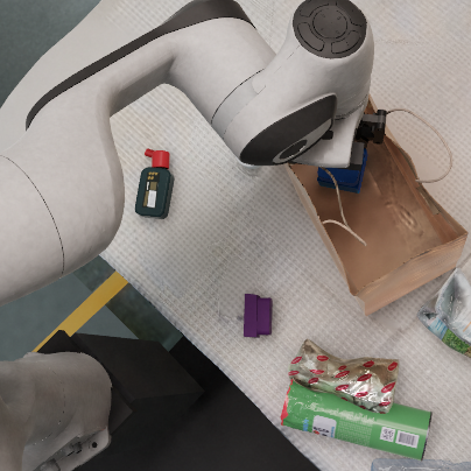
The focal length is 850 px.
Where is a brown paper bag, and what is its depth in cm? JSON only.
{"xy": [402, 254], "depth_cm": 128.3}
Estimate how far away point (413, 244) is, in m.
1.285
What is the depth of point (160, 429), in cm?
162.9
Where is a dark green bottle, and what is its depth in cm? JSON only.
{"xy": [160, 192], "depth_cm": 130.8}
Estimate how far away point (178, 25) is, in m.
0.806
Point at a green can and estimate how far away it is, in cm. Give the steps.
Position in the image: (399, 429)
Opposite edges: (284, 401), (427, 436)
Size in the image = √((427 − 284)² + (436 − 401)²) = 147 px
Actual size ≈ 20.3 cm
Depth = focal length × actual size / size in the image = 850 × 20.3 / 147 = 117.4 cm
